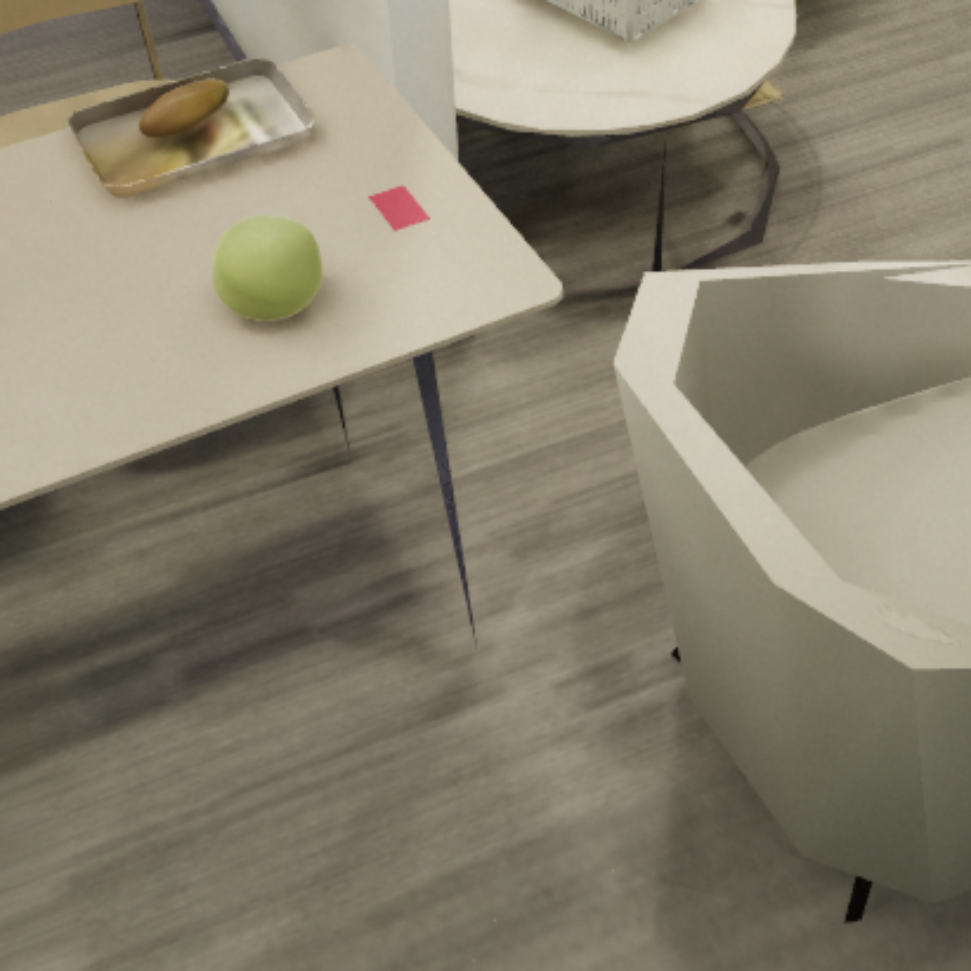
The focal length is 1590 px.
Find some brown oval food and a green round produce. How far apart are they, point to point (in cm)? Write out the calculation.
Brown oval food: pixel (194, 105), depth ≈ 212.5 cm
Green round produce: pixel (263, 251), depth ≈ 181.9 cm
Gap in the image plane ≈ 26.1 cm
Depth gap = 212.5 − 181.9 = 30.6 cm
Total distance = √(gap in the image plane² + depth gap²) = √(26.1² + 30.6²) = 40.2 cm
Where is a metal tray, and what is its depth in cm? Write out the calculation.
Position in the image: (277, 116)
Opposite edges: (85, 158), (298, 94)
Size in pixels = √((298 − 85)² + (158 − 94)²) = 222 px
Physical size ≈ 30.0 cm
Distance = focal length × physical size / size in pixels = 1590 × 30.0 / 222 = 214.9 cm
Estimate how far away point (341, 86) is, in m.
2.224
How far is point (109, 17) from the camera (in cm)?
378.8
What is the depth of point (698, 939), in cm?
209.4
